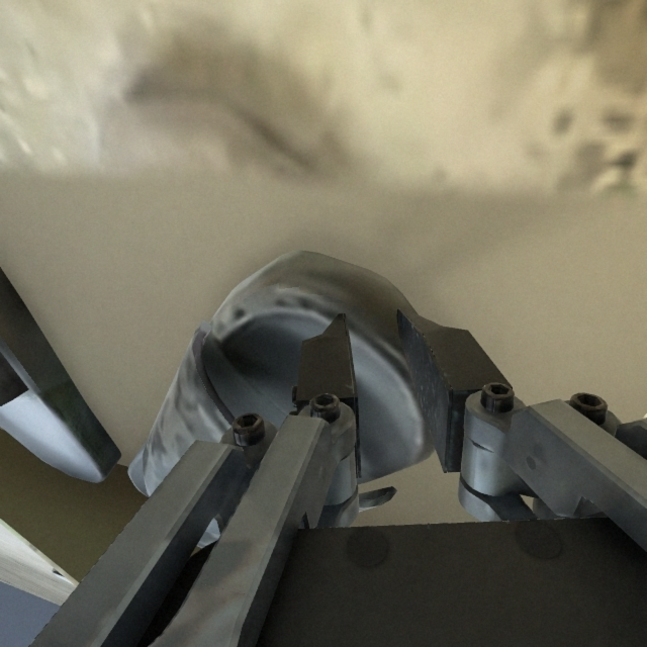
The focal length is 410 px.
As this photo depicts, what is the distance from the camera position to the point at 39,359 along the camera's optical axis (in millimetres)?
244

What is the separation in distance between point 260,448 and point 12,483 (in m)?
0.41

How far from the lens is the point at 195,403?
0.485ft

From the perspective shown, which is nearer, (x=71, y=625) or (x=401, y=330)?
(x=71, y=625)

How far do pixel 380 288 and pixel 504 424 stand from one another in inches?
3.09

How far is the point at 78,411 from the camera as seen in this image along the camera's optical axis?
0.29 meters

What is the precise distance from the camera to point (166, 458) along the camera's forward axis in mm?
173

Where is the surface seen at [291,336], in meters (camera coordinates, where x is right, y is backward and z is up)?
(-0.011, -0.145, -0.005)

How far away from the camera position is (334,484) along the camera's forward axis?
2.79 inches

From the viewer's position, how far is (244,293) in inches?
5.74

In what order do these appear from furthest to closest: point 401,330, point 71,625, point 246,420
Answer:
point 401,330
point 246,420
point 71,625

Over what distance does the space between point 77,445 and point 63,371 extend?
0.218 feet

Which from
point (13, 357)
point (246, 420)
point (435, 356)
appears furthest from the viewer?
point (13, 357)

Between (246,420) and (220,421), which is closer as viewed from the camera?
(246,420)

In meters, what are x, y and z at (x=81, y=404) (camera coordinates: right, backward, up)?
(-0.172, -0.288, -0.058)

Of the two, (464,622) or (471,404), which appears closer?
(464,622)

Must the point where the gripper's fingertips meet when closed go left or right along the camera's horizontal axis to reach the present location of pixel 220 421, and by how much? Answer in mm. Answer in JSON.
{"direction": "left", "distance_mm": 52}

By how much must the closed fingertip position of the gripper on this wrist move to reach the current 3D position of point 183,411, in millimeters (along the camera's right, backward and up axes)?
(-69, -19, -36)

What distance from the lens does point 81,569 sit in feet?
0.99

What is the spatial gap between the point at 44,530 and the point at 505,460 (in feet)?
1.27

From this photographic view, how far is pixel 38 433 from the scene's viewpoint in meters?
0.30

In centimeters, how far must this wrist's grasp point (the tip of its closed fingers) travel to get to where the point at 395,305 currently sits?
1.0

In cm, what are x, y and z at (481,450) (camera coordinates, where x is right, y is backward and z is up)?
(2.7, -7.0, -2.2)

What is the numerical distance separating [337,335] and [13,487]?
1.283 ft

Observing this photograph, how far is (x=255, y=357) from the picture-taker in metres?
0.16

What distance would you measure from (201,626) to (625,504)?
0.04m

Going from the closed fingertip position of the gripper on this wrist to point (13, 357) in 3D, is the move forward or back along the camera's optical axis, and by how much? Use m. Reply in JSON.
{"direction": "forward", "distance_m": 0.091}
